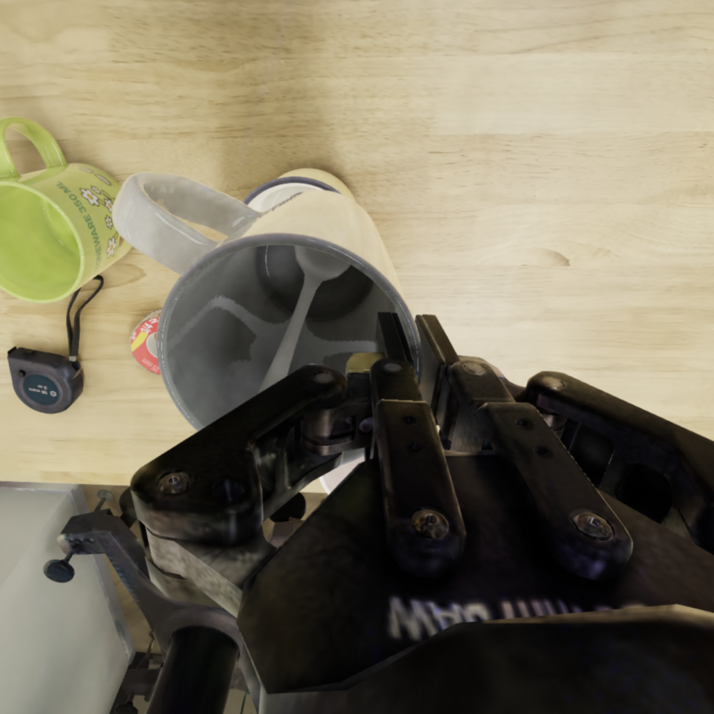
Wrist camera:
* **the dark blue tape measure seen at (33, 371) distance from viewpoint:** 437 millimetres
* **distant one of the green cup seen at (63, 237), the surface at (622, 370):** the surface at (622, 370)
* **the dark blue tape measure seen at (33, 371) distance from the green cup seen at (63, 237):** 134 millimetres
